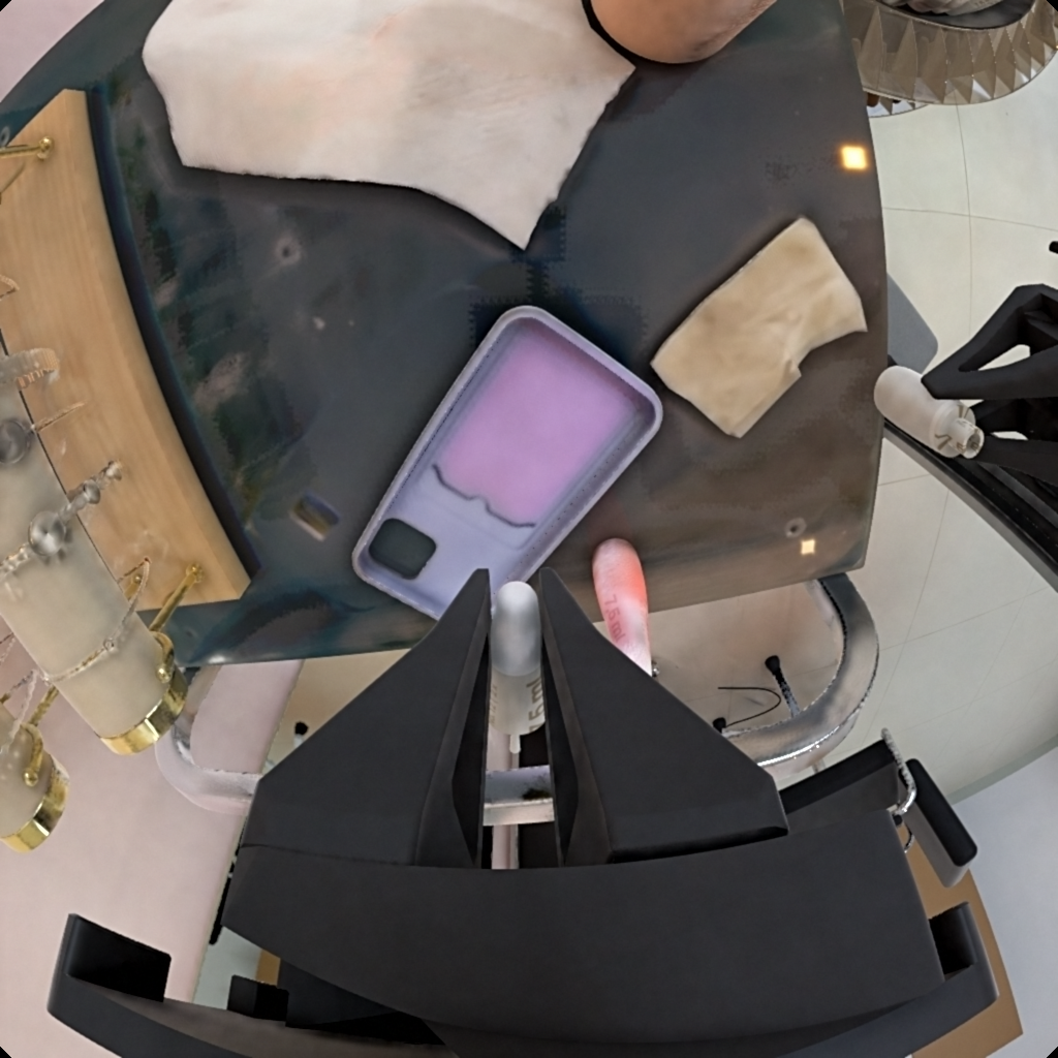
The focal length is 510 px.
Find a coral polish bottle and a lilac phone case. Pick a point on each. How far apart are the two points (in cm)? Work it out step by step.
Coral polish bottle: at (615, 579), depth ~ 21.5 cm
Lilac phone case: at (546, 389), depth ~ 20.2 cm
Offset in the image plane ~ 8.4 cm
Depth offset = 21.5 - 20.2 = 1.3 cm
Total distance = sqrt(offset in the image plane**2 + depth offset**2) = sqrt(8.4**2 + 1.3**2) = 8.5 cm
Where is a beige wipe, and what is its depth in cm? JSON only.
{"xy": [709, 360], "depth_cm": 18.8}
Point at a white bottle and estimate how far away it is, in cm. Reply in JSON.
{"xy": [948, 437], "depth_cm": 13.0}
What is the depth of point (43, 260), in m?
0.143
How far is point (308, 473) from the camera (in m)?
0.226
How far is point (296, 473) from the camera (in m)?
0.226
